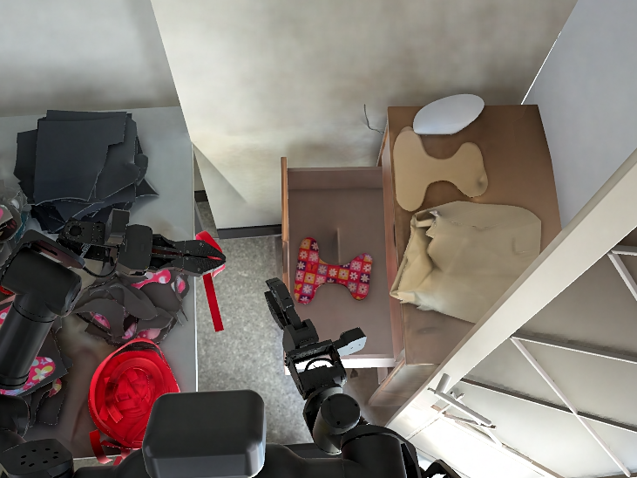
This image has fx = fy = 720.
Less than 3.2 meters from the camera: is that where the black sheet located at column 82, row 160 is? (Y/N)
Y
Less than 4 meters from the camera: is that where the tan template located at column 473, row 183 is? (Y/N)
Y
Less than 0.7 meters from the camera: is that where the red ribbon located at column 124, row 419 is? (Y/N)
N
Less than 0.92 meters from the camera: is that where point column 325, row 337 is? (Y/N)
N
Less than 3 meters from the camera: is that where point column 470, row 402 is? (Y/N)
Y
